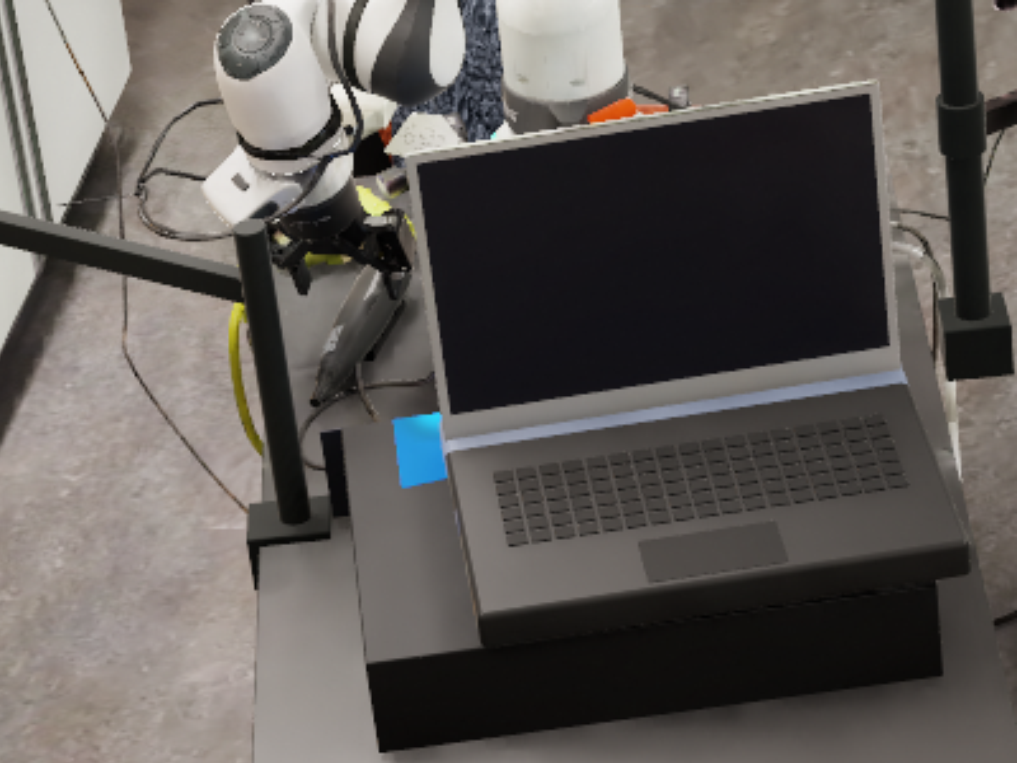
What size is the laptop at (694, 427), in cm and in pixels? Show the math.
Physical size ≈ 40.4 cm
Edges: (646, 114), (723, 612)
Size in pixels = √((723 - 646)² + (612 - 114)²) = 504 px
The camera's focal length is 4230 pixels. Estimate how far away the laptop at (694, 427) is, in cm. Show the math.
Distance = focal length · physical size / size in pixels = 4230 · 40.4 / 504 = 339.1 cm
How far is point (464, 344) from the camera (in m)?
3.43
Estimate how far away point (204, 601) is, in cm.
488.1
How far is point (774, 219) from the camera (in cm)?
339.9
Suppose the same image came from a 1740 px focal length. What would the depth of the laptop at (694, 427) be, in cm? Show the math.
Distance = focal length · physical size / size in pixels = 1740 · 40.4 / 504 = 139.5 cm
